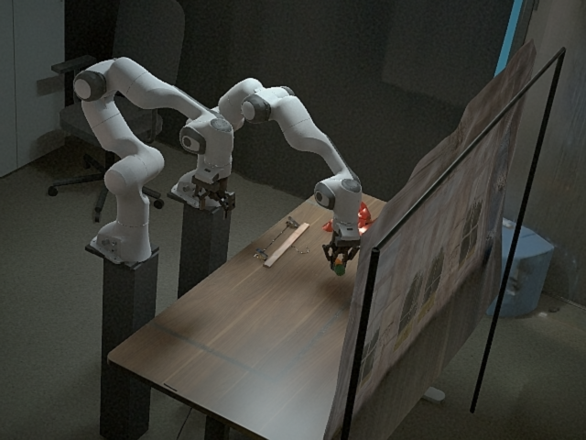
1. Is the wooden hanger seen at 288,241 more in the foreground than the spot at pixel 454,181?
no
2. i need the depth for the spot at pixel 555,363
roughly 4.78 m
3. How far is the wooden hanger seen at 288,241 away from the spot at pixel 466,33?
roughly 1.73 m
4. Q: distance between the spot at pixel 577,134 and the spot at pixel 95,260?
roughly 2.46 m
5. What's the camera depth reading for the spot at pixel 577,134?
roughly 4.84 m
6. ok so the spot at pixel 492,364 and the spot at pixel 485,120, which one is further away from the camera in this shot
the spot at pixel 492,364
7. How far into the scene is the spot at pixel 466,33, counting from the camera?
roughly 4.89 m
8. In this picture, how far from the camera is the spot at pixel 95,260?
roughly 5.06 m
